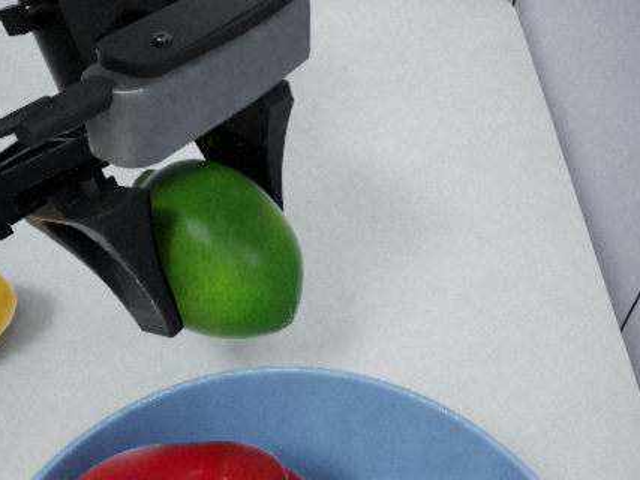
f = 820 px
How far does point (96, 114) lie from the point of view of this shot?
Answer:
21.0 cm
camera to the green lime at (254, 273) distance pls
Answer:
32.1 cm
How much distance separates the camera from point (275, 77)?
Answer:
25.8 cm
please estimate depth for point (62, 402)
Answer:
40.0 cm
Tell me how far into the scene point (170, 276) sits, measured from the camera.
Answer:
32.3 cm
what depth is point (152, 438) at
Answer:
29.7 cm
